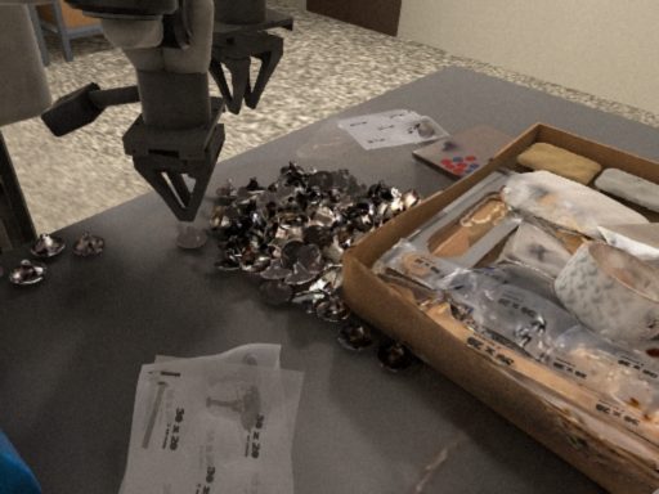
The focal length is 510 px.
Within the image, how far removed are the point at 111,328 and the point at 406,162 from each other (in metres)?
0.43

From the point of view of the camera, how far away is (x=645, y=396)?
35.4 cm

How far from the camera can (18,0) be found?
276 mm

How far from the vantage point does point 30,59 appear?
584mm

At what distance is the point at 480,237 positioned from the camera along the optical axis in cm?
51.4

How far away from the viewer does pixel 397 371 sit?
0.41 meters

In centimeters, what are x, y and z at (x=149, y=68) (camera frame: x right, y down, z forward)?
(-14.0, -13.9, 39.9)

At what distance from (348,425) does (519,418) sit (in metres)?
0.12

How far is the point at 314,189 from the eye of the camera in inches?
22.63

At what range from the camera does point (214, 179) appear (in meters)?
0.63

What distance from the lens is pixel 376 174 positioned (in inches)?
26.20

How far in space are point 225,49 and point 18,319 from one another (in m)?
0.31

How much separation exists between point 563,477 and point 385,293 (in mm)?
177

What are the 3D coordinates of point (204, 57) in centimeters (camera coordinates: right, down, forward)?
(-9.7, -14.6, 39.4)

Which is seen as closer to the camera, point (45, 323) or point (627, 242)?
point (45, 323)

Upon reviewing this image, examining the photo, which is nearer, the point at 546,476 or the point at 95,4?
the point at 95,4

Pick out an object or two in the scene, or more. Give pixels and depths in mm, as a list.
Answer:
- clear plastic packaging (532, 299): 399 mm
- brown cardboard box (613, 468): 323 mm
- knob (188, 234): 515 mm

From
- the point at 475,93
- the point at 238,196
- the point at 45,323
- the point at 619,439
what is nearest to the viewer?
the point at 619,439
